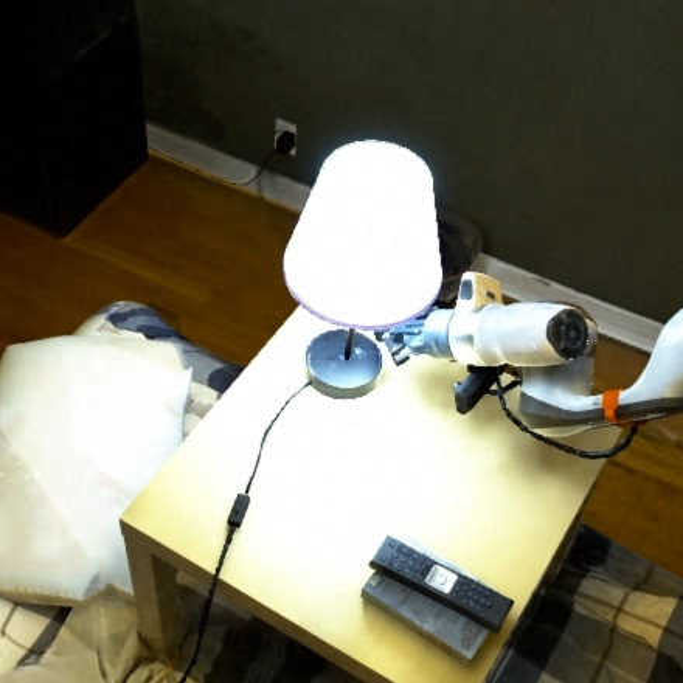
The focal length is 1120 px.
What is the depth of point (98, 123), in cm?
331.4
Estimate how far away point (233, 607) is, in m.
1.976
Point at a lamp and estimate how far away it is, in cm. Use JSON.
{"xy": [353, 244], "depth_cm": 143.5}
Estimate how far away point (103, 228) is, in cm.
349.0
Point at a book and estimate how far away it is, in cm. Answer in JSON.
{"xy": [447, 634], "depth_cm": 146.4}
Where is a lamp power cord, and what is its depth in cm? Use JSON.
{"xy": [235, 516], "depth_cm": 158.6}
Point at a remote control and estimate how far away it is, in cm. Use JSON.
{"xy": [432, 581], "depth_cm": 148.5}
